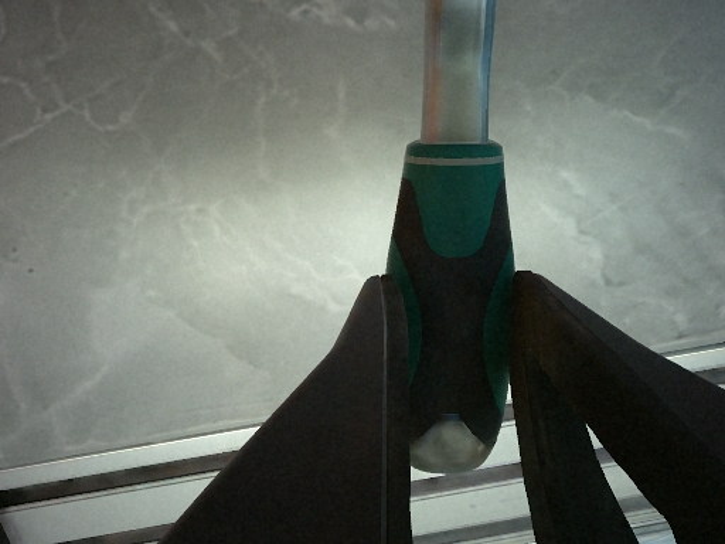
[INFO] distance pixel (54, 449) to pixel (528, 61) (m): 0.217
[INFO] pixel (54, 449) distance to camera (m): 0.235
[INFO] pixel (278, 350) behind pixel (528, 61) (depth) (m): 0.031
